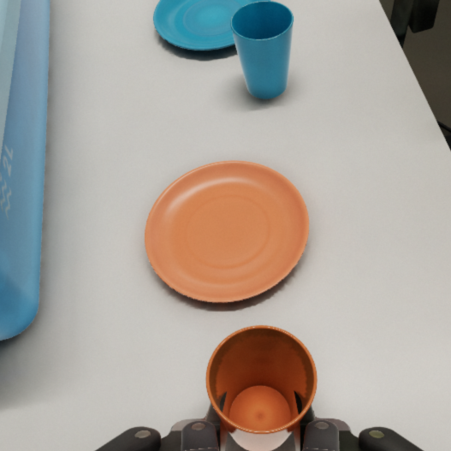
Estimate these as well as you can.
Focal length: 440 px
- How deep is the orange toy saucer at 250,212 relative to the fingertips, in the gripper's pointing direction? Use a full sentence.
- The gripper's remaining advance to be level with the orange toy saucer at 250,212 is 77 mm.
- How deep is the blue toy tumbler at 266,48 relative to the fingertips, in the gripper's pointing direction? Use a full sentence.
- The gripper's remaining advance to be level with the blue toy tumbler at 266,48 is 94 mm.
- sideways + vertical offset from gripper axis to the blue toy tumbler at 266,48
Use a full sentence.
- Aligning the claw with the blue toy tumbler at 266,48 in the tool frame takes 3 mm right and 194 mm up.
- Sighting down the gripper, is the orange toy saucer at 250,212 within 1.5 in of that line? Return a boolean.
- false
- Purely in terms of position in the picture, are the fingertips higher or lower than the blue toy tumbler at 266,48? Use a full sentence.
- In the picture, the fingertips appear lower than the blue toy tumbler at 266,48.
